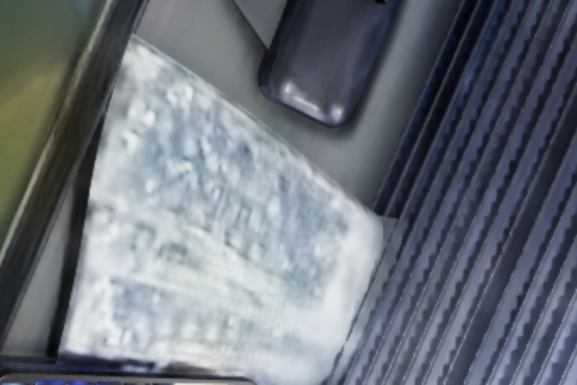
the bubble wrap bag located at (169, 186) horizontal side vs hand	left
tool-frame planar gripper move to the black battery cover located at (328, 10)	right: 0.9 centimeters; up: 2.6 centimeters
pixel (365, 68) side relative to gripper (left/right)	right
the black battery cover depth estimate	33.7 centimeters
